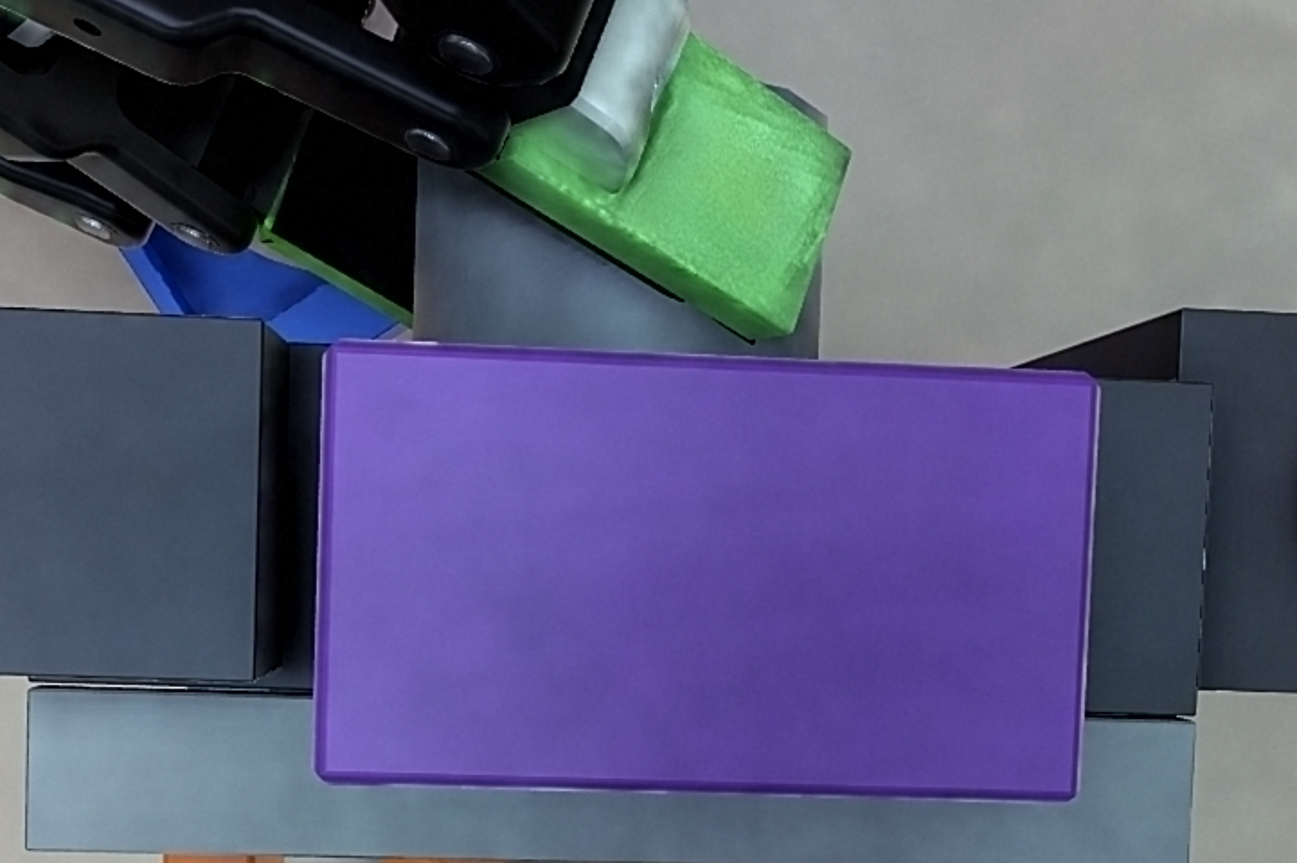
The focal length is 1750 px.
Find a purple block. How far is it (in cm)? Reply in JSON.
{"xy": [711, 592], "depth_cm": 10.2}
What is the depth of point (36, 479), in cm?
14.2
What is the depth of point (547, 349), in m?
0.102
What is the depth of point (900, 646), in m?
0.103
